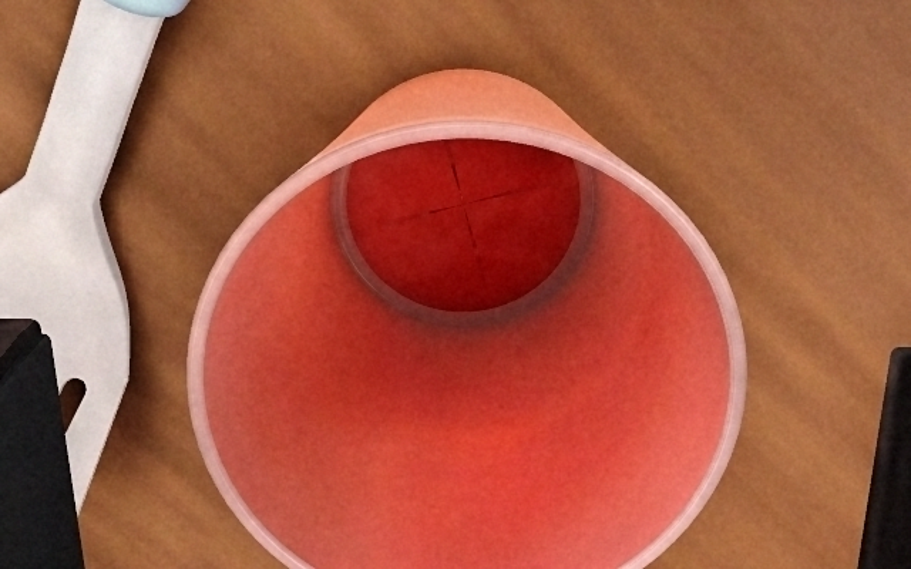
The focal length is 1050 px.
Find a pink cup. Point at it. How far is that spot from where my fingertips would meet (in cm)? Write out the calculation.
Where the fingertips would meet: pixel (464, 469), depth: about 7.2 cm
Pink cup: pixel (544, 289), depth: about 13.1 cm
Forward = object depth - fingertip depth = 13.1 - 7.2 = 5.9 cm
Right of the fingertips: about 1.1 cm
Down from the fingertips: about -1.2 cm
Total distance = sqrt(forward^2 + right^2 + down^2) = sqrt(5.9^2 + 1.1^2 + (-1.2)^2) = 6.1 cm
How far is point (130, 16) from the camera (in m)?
0.11
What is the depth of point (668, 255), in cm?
9.5
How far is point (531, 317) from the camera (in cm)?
13.0
